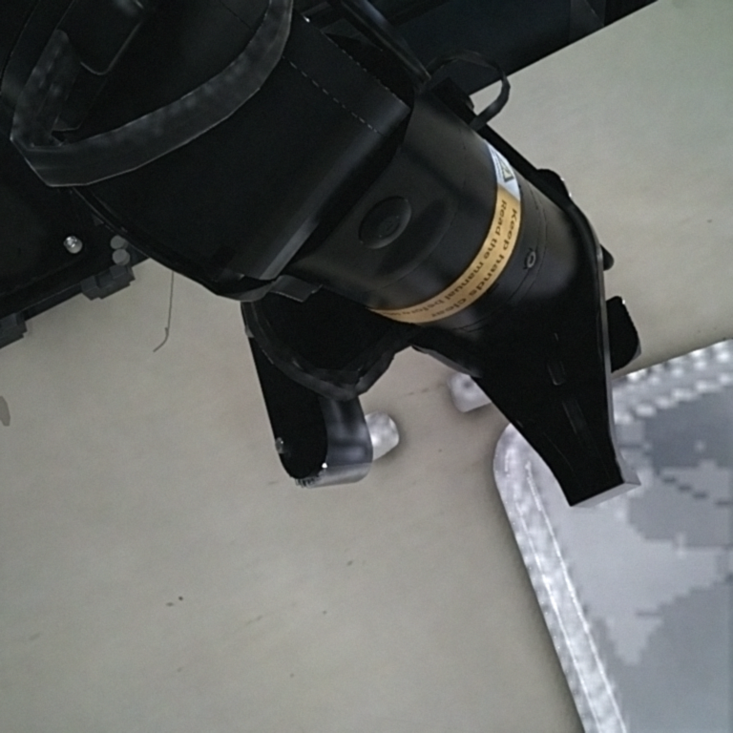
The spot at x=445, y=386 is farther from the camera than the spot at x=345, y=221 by 10.4 inches.
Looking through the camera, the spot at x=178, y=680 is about 16.9 inches away.
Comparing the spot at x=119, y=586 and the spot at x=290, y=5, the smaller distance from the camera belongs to the spot at x=290, y=5.
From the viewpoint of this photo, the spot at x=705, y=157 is 18.2 inches away.
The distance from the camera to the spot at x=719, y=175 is 18.0 inches.
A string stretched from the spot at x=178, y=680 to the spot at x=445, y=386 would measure 7.9 inches.
